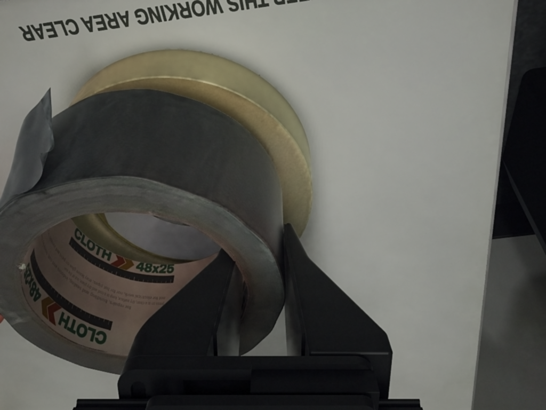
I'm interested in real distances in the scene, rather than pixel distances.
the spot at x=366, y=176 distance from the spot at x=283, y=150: 56 mm
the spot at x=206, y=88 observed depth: 209 mm
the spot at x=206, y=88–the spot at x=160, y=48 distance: 33 mm
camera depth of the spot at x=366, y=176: 264 mm
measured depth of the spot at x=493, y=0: 209 mm
